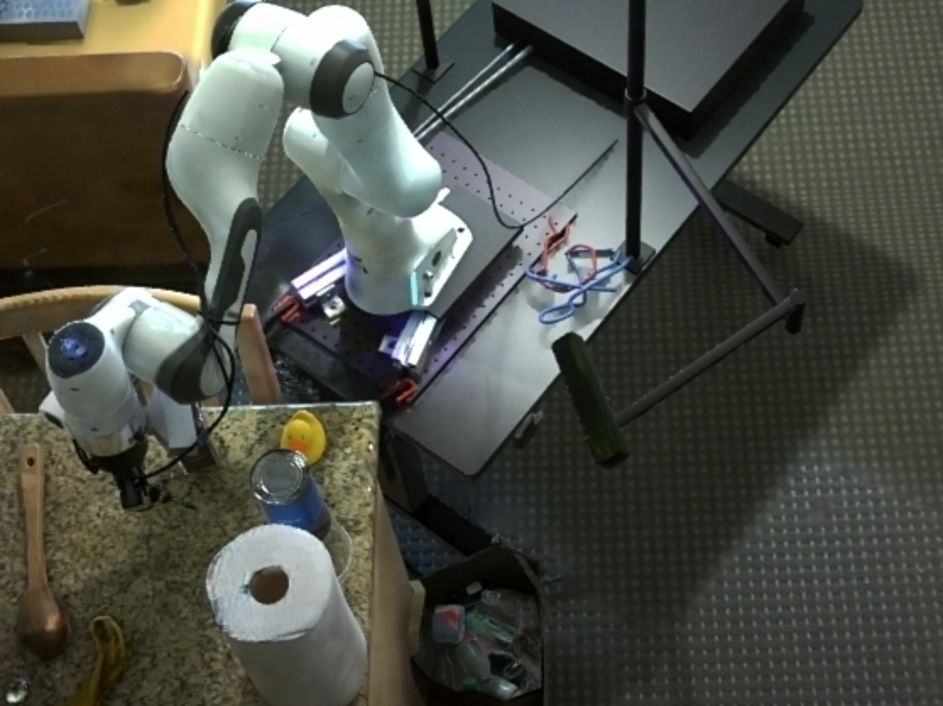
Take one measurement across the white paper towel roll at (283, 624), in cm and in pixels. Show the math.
Physical span ≈ 13.9 cm
Opposite edges: (233, 650), (342, 595)
Span in pixels = √((342 − 233)² + (650 − 595)²) = 122 px
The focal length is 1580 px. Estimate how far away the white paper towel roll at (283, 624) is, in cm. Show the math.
Distance from the camera = focal length × physical span / span in pixels = 1580 × 13.9 / 122 = 180.0 cm
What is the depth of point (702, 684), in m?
2.988
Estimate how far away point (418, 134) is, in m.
2.824
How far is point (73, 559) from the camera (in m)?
2.167
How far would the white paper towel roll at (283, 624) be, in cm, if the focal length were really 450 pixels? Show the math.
Distance from the camera = focal length × physical span / span in pixels = 450 × 13.9 / 122 = 51.3 cm
